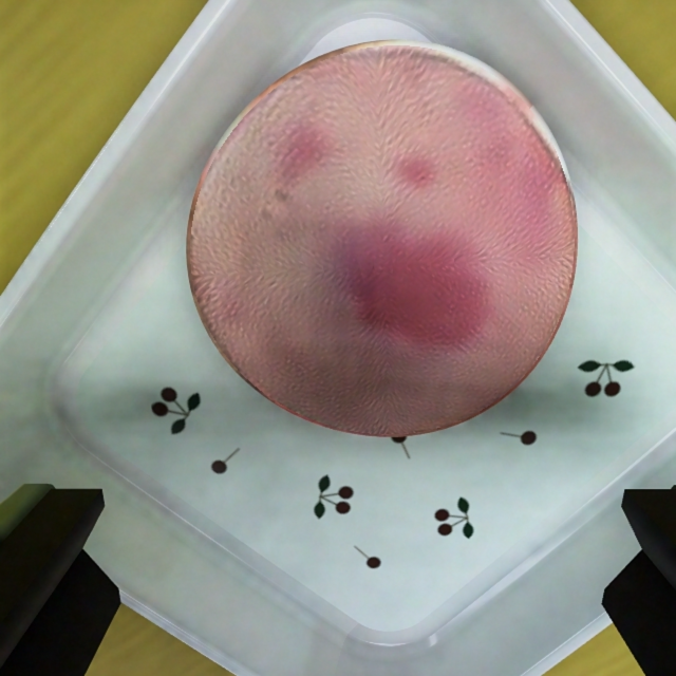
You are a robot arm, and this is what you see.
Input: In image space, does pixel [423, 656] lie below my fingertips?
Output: Yes.
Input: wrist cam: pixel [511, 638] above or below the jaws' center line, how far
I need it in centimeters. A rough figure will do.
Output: 6 centimeters down.
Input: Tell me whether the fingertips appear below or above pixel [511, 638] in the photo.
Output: In the photo, the fingertips are above pixel [511, 638].
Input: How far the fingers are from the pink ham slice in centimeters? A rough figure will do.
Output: 5 centimeters.
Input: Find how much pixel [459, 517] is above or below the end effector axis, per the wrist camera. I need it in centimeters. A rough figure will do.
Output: 3 centimeters down.
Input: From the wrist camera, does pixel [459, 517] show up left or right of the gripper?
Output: Right.
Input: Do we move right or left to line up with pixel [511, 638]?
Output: Right.
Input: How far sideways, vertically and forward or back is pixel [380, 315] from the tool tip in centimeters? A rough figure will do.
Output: 1 centimeter to the right, 2 centimeters up and 3 centimeters forward.
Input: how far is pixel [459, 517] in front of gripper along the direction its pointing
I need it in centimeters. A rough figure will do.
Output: 4 centimeters.
